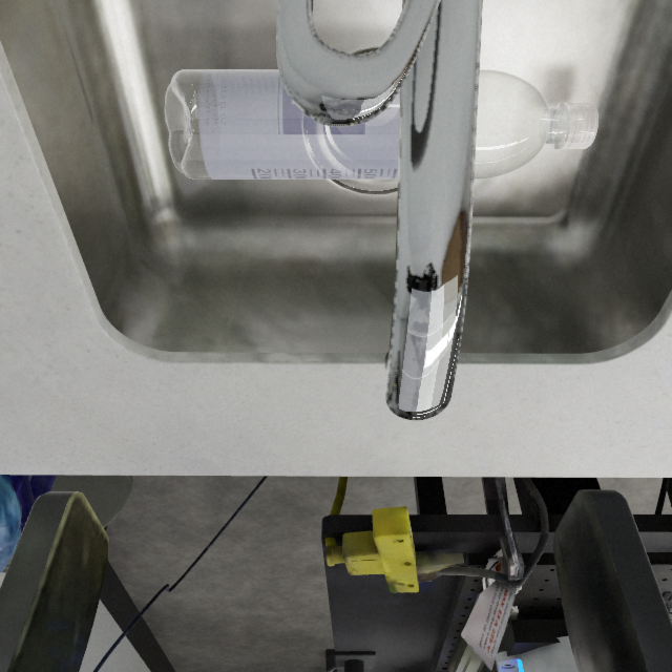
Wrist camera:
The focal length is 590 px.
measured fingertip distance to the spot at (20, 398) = 411mm.
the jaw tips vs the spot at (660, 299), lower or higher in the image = Lower.
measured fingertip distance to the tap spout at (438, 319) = 92mm.
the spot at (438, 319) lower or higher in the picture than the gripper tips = Higher.
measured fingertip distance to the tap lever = 80mm.
